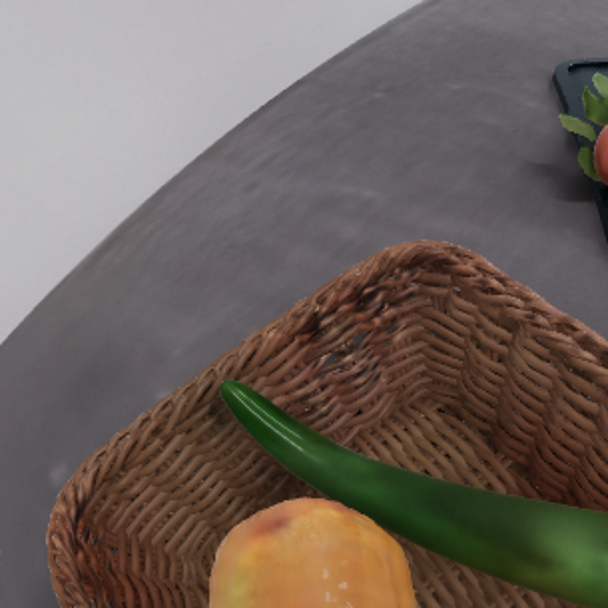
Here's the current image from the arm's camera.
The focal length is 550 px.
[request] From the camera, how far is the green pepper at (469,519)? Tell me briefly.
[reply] It's 150 mm away.
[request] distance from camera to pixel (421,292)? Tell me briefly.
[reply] Around 211 mm.
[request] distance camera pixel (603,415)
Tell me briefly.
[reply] 147 mm from the camera.
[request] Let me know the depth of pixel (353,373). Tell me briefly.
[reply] Pixel (353,373) sits about 214 mm away.
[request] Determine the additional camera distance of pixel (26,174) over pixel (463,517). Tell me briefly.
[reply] Something like 263 mm.
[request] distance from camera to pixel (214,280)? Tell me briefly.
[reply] It's roughly 360 mm from the lens.
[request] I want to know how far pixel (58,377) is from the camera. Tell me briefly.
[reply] Estimated at 356 mm.
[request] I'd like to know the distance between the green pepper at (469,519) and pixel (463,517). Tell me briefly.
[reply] My estimate is 2 mm.
